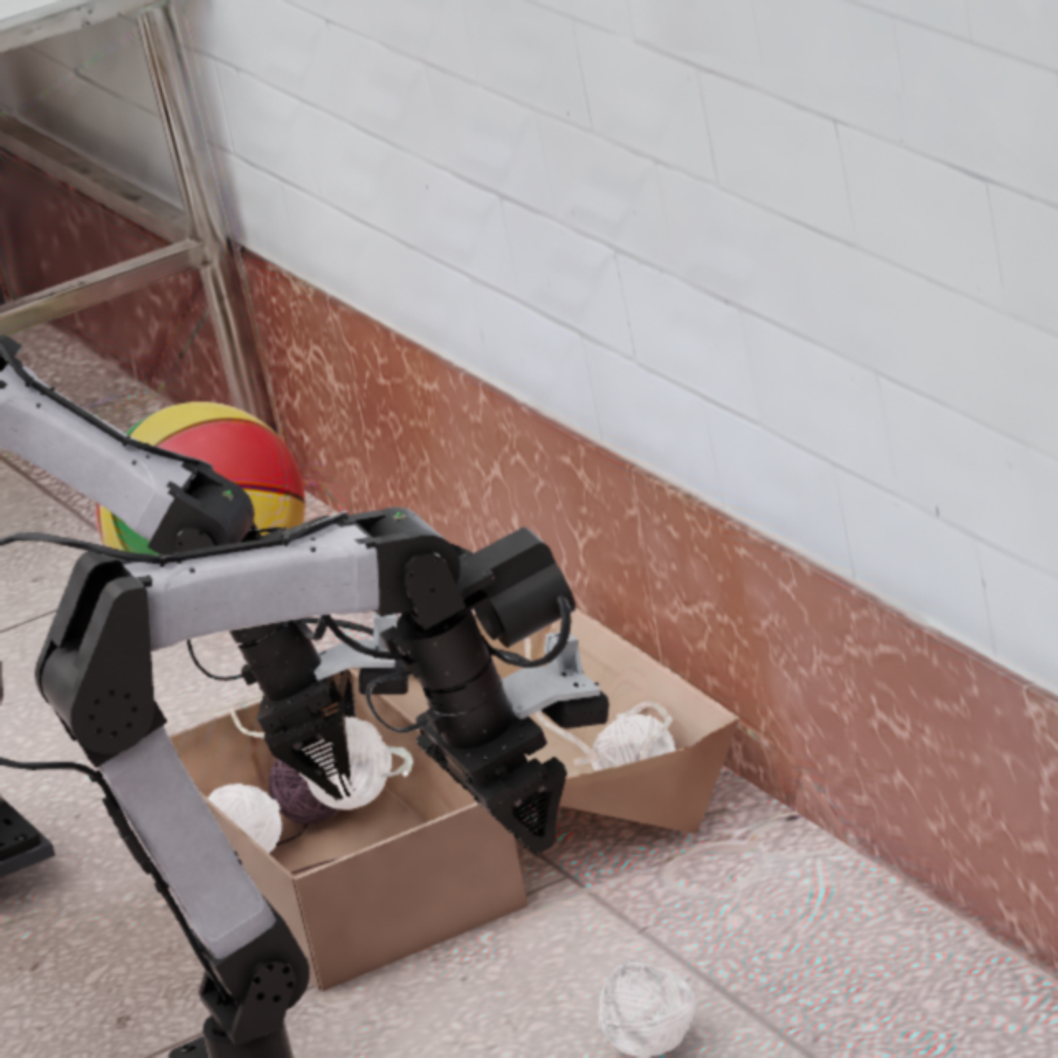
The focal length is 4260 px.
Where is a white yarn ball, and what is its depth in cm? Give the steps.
Location: (637, 1019)
Edge pixels: (600, 996), (688, 1025)
Span in pixels = √((688 - 600)² + (1025 - 996)²) = 93 px
True span ≈ 7.2 cm
Distance = focal length · true span / span in pixels = 4260 · 7.2 / 93 = 329.8 cm
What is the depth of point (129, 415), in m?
4.699
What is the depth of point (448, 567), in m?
3.114
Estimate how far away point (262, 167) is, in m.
4.229
